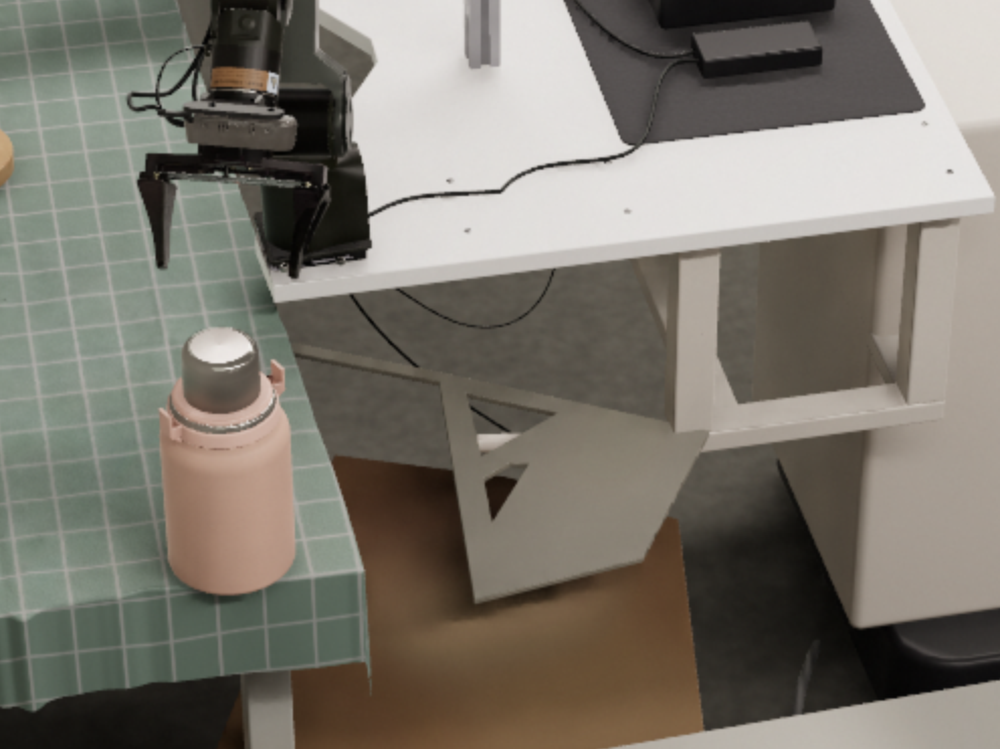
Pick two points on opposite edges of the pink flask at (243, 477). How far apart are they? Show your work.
Physical size ≈ 10.4 cm
Opposite edges: (163, 484), (292, 474)
Size in pixels = √((292 - 163)² + (484 - 474)²) = 129 px
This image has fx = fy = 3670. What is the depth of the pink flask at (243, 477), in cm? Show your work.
Distance = focal length · physical size / size in pixels = 3670 · 10.4 / 129 = 295.9 cm
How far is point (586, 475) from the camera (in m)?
3.47
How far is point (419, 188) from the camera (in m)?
3.39
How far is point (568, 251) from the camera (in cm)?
332.7
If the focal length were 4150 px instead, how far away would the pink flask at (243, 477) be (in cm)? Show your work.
Distance = focal length · physical size / size in pixels = 4150 · 10.4 / 129 = 334.6 cm
